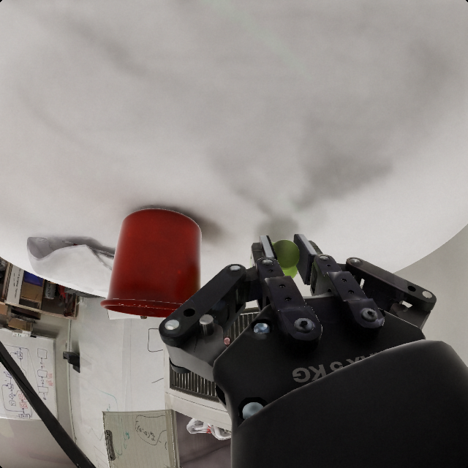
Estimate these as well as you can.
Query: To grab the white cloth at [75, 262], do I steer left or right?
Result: left
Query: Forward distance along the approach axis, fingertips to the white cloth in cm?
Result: 8.0 centimeters
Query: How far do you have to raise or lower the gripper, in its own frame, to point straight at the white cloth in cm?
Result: down: 5.9 centimeters
